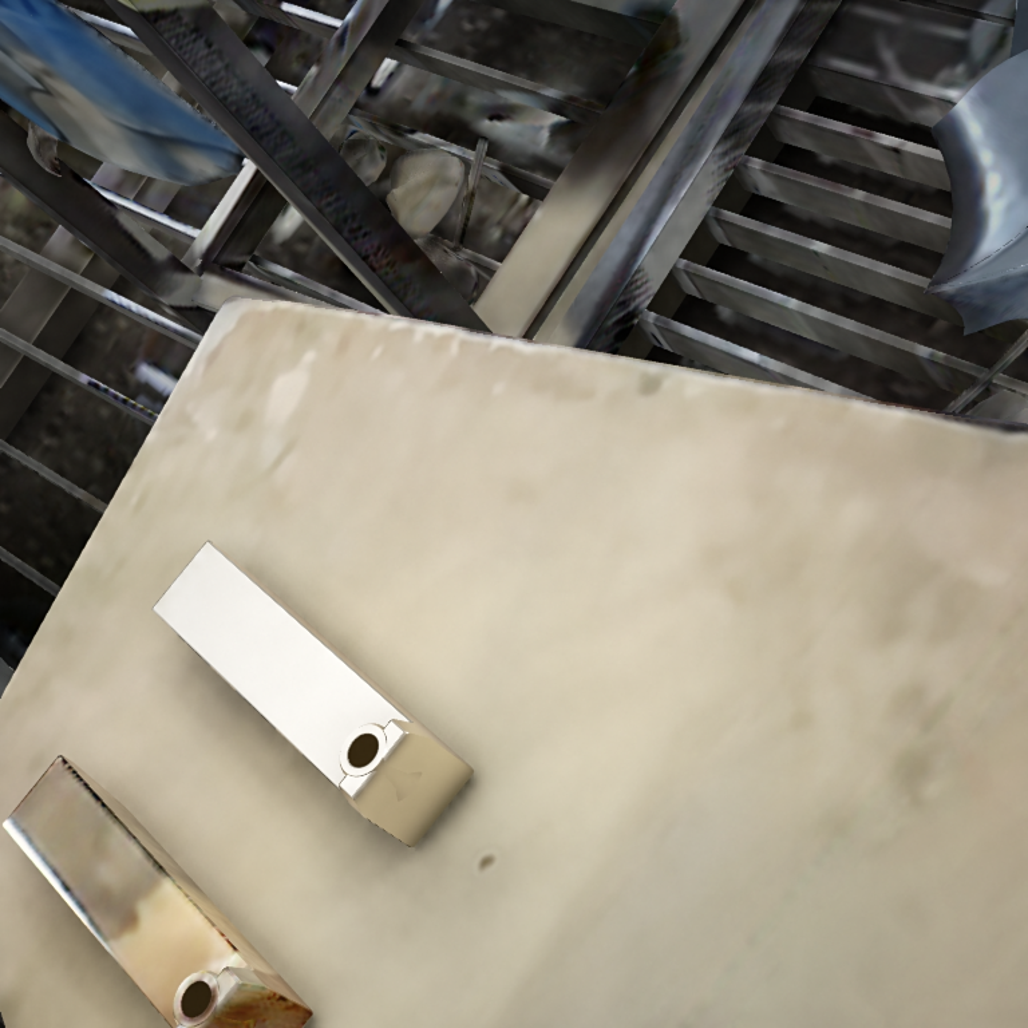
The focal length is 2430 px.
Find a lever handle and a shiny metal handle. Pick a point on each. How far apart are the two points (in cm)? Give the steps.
Lever handle: pixel (383, 778), depth ≈ 62.9 cm
Shiny metal handle: pixel (158, 910), depth ≈ 66.1 cm
Gap across the image ≈ 7.4 cm
Depth gap = 66.1 - 62.9 = 3.2 cm
Straight-line distance = √(gap across the image² + depth gap²) = √(7.4² + 3.2²) = 8.1 cm
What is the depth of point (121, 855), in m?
0.678
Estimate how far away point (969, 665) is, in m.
0.585
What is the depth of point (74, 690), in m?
0.750
